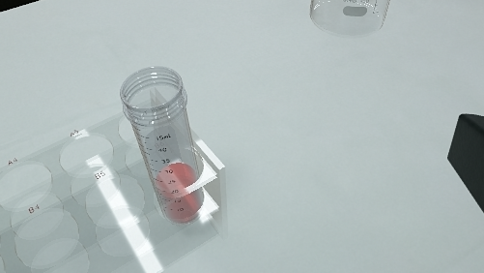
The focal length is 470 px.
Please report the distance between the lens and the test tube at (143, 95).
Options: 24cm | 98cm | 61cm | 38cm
24cm

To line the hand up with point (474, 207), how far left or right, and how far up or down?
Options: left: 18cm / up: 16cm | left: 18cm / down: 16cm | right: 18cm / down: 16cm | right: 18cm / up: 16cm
right: 18cm / down: 16cm

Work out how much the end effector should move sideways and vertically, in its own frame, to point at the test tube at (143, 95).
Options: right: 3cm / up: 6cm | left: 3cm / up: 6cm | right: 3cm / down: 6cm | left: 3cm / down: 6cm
left: 3cm / down: 6cm

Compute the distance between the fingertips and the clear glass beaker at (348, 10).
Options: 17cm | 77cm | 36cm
36cm

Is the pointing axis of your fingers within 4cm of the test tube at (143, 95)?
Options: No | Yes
No

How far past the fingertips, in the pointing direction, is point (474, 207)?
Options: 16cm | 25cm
16cm

